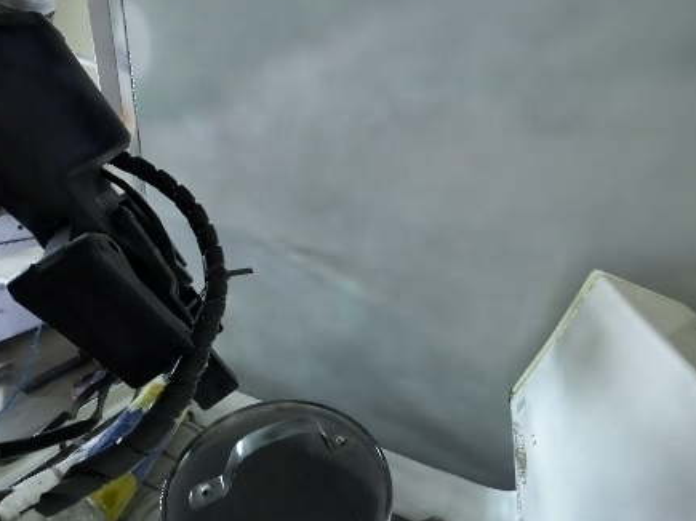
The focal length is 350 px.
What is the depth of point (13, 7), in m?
0.13
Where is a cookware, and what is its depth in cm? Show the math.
Pixel: (316, 520)
Edges: (158, 507), (392, 507)
Size in the image = 392 - 158 = 234 px
Real size ≈ 15.7 cm
Depth = focal length × real size / size in the image = 350 × 15.7 / 234 = 23.5 cm
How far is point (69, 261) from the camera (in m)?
0.10
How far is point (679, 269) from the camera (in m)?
0.29
